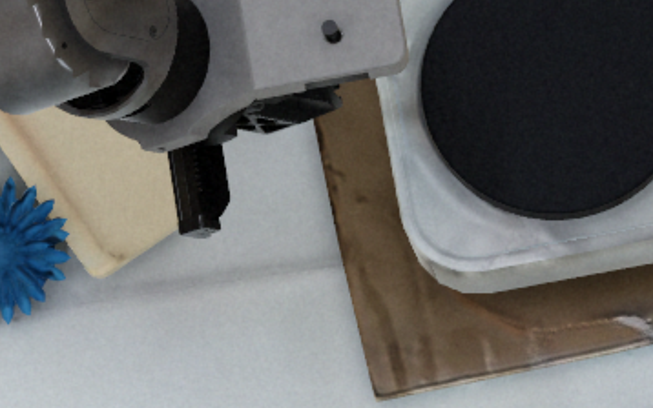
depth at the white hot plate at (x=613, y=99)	1.53 m
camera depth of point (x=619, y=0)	1.54 m
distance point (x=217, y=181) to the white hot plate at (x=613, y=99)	0.18 m
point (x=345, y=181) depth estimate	1.59 m
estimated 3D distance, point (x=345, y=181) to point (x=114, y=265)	0.10 m
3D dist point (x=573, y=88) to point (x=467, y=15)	0.05 m
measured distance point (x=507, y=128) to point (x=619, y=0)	0.07 m
